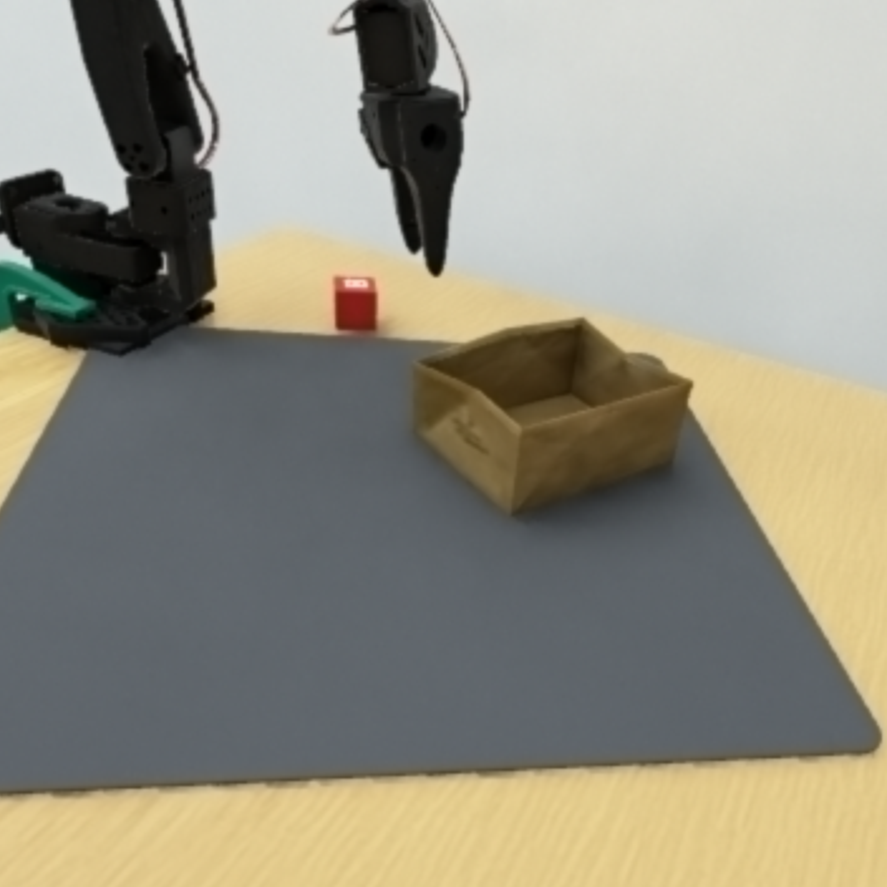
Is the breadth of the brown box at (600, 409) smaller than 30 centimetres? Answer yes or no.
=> yes
